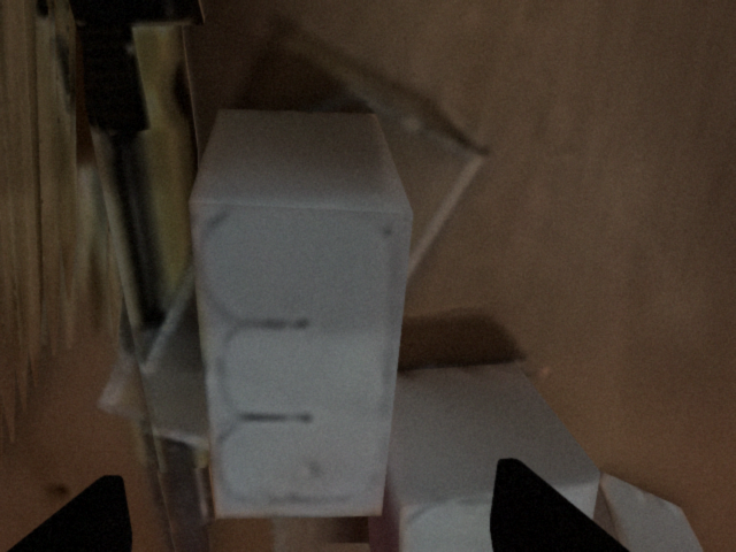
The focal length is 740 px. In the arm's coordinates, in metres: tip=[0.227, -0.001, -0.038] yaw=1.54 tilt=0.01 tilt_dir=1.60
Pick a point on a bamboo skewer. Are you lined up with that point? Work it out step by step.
Bamboo skewer: at (44, 63)
Where the gripper would land: (313, 358)
Offset right in the picture ≈ -0.059 m
Offset up in the picture ≈ 0.047 m
Picture right, in the arm's axes = (cos(yaw), sin(yaw)) = (cos(1.54), sin(1.54)) = (0.031, 1.000)
Picture up, in the arm's axes = (-sin(yaw), cos(yaw)) = (-1.000, 0.031)
Move = offset right * picture right + offset up * picture up = -0.059 * (0.031, 1.000) + 0.047 * (-1.000, 0.031) = (-0.049, -0.058) m
Goal = tip + move = (0.227, -0.001) + (-0.049, -0.058) = (0.178, -0.059) m
Distance to move = sqrt((-0.049)^2 + (-0.058)^2) = 0.076 m
Lined up (within 0.02 m)? 0.076 >= 0.02, so no
